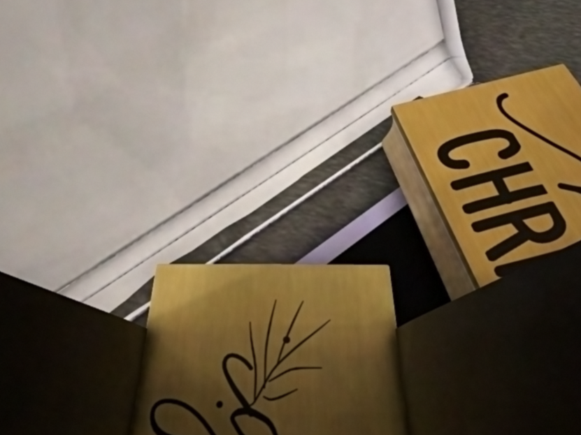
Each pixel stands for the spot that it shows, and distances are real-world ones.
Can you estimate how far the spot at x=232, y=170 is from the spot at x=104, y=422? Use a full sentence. The real-world distance between the spot at x=104, y=422 and the spot at x=232, y=170 is approximately 8.1 cm.
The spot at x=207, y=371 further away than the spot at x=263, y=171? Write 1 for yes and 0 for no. 0
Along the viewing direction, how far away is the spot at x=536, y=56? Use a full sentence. The distance between the lens and the spot at x=536, y=56 is 15.8 cm.
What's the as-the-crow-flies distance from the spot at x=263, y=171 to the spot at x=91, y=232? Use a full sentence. A string stretched from the spot at x=263, y=171 to the spot at x=91, y=232 would measure 5.5 cm.
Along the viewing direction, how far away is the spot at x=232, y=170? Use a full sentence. The spot at x=232, y=170 lies at roughly 12.6 cm from the camera.
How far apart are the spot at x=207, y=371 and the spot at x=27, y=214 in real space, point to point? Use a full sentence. Between the spot at x=207, y=371 and the spot at x=27, y=214, the distance is 6.7 cm.
